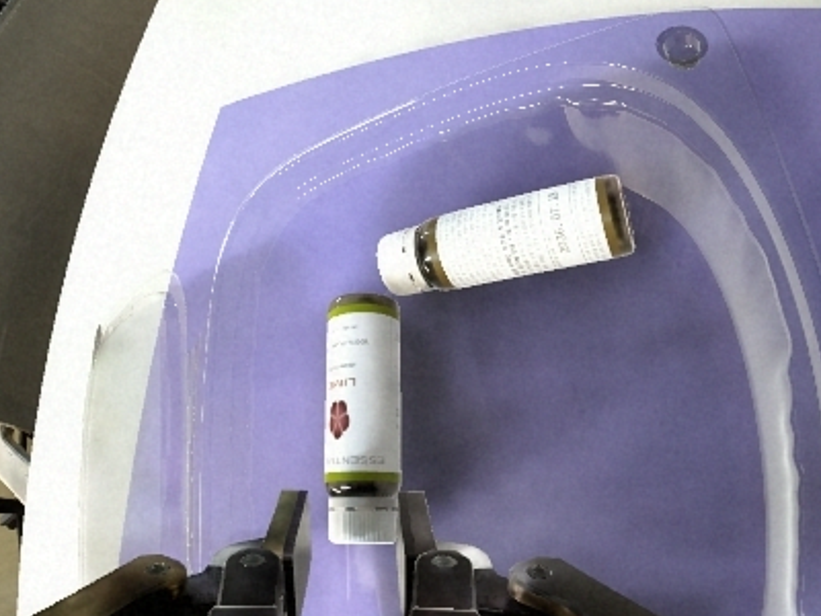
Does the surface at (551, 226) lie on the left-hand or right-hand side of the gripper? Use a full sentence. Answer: From the hand's current position, the surface at (551, 226) is to the right.
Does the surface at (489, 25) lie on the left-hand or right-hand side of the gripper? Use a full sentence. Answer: From the hand's current position, the surface at (489, 25) is to the right.
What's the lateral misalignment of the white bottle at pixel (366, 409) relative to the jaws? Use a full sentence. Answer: Centering the tool tip on the white bottle at pixel (366, 409) calls for a sideways translation of 0.003 metres right.
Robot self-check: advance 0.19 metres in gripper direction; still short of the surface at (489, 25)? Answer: no
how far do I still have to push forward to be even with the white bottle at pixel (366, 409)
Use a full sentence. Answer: The remaining forward travel before the fingers are even with the white bottle at pixel (366, 409) is 0.021 metres.
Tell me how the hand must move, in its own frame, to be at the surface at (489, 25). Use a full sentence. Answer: Using the gripper's own axes, the move from the fingertips to the surface at (489, 25) is 0.055 metres right, 0.173 metres up and 0.091 metres forward.
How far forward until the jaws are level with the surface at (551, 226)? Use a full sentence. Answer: Counting only the direction the gripper points, the surface at (551, 226) is ahead of the jaw tips by 0.010 metres.
